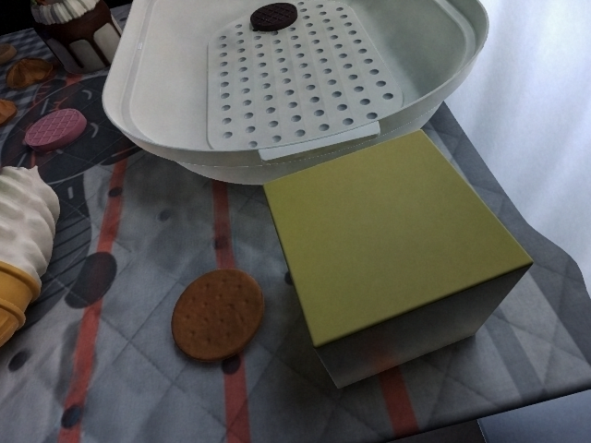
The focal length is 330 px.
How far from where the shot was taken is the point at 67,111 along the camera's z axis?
0.932 feet

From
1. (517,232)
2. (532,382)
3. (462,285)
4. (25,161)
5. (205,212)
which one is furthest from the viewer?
(25,161)

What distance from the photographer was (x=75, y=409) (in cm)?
14.8

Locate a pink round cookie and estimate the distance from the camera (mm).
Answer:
(66, 120), 276 mm

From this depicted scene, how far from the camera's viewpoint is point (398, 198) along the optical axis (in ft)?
0.327

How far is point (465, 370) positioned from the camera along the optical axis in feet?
0.406

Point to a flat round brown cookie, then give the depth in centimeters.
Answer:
[219,315], 15.3 centimeters

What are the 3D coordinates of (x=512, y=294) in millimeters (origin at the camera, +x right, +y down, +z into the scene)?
(93, 31, 136)

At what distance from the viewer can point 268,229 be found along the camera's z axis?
182mm

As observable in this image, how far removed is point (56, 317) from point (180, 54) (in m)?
0.227

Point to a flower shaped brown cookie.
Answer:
(33,68)

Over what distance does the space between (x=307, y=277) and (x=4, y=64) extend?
1.553ft

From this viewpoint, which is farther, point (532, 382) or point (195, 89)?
point (195, 89)

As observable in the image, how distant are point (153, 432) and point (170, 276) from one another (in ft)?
0.229

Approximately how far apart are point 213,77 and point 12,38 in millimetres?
333

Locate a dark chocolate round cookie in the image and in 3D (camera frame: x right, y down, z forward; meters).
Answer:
(262, 21), at (-0.029, -0.185, 0.308)

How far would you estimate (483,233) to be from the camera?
0.286ft

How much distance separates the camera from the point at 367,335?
0.279ft

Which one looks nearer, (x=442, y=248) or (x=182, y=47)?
(x=442, y=248)

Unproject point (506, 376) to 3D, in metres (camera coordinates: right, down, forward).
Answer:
(0.080, 0.058, 0.120)

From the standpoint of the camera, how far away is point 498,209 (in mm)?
160
